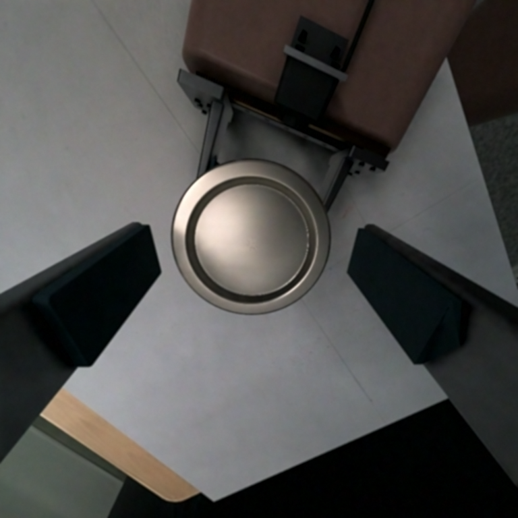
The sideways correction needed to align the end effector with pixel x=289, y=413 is 43 mm right.
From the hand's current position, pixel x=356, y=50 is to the right.
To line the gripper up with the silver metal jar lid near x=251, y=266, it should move 2 mm left and 13 mm down.
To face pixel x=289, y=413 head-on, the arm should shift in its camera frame down.
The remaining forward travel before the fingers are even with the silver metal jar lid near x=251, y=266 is 9 mm.
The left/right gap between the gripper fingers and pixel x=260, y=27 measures 4 mm right.
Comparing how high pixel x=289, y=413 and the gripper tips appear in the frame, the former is lower.
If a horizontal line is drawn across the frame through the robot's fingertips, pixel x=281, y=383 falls below it.
